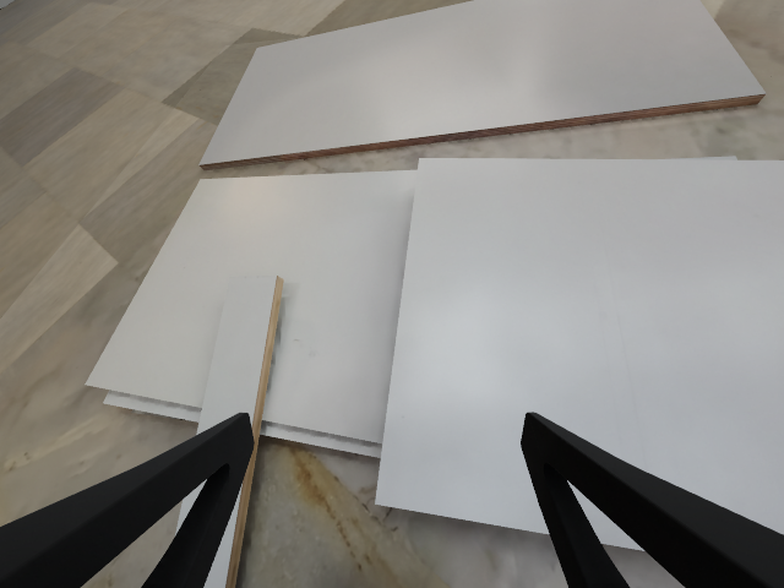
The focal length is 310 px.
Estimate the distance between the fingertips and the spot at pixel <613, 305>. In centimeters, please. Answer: Around 40 cm, I'd say.
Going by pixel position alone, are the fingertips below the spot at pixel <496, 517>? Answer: No.
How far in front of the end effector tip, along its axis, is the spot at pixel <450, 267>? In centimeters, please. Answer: About 34 cm along the axis.
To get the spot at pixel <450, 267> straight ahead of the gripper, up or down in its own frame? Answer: For pointing at the spot at pixel <450, 267>, the required vertical shift in the gripper's frame is down.
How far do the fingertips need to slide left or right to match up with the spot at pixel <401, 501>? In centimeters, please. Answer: Roughly 1 cm right for the spot at pixel <401, 501>.
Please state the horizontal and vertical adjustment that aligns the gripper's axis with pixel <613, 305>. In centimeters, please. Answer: The sideways and vertical offset from the gripper's axis to pixel <613, 305> is 28 cm right and 7 cm down.
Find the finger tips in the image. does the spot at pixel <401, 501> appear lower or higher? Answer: In the image, the spot at pixel <401, 501> appears lower than the finger tips.
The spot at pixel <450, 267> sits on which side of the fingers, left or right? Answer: Right, judging by the image.
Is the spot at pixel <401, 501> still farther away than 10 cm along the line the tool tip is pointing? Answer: yes
